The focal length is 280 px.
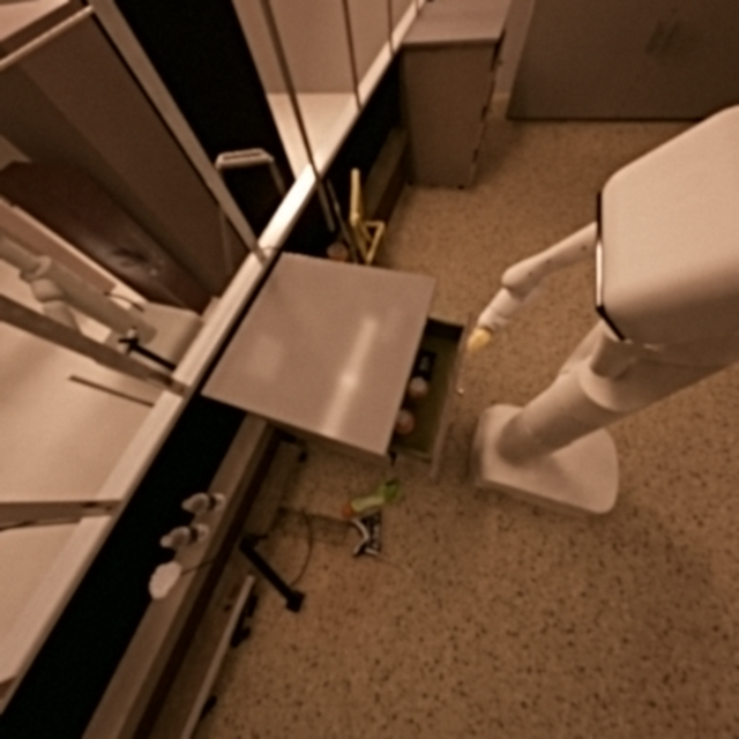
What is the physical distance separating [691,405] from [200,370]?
7.456ft

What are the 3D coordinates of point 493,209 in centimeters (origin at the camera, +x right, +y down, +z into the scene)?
(98.4, -126.8, 218.2)

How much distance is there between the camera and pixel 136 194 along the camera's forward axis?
1.37m

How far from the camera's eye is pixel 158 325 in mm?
1744

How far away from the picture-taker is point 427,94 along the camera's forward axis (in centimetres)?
182.8

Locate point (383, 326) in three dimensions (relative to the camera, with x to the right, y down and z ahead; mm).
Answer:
(44, -133, 846)

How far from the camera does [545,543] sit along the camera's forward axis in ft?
4.18

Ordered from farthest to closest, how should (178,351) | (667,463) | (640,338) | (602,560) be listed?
(178,351) > (667,463) > (602,560) > (640,338)

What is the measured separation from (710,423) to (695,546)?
609 mm

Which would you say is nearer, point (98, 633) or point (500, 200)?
point (98, 633)

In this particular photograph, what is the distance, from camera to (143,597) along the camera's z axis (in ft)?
3.13

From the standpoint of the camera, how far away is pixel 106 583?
32.16 inches

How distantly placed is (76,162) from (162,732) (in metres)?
2.46

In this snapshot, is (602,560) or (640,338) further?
(602,560)

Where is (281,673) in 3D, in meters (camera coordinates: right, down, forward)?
(-0.388, 1.337, 1.209)

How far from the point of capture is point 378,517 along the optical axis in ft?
4.48

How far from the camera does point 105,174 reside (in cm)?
131.7

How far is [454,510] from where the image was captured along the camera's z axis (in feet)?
4.51

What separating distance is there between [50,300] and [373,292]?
1446mm

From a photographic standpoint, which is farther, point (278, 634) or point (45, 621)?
point (278, 634)

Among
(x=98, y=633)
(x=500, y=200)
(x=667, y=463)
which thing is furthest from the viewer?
(x=500, y=200)

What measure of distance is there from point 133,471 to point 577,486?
1510mm

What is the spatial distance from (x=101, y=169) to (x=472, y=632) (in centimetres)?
268.2
